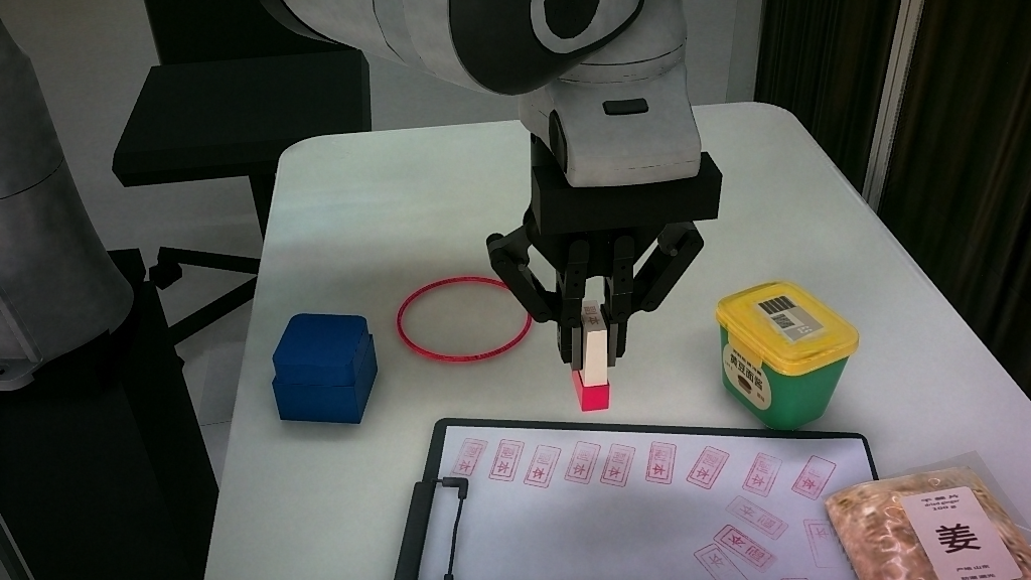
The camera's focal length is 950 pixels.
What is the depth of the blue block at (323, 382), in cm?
72.8
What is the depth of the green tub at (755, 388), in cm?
68.1
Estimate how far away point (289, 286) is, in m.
0.862
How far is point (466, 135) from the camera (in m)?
1.094
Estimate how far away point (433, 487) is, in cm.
64.7
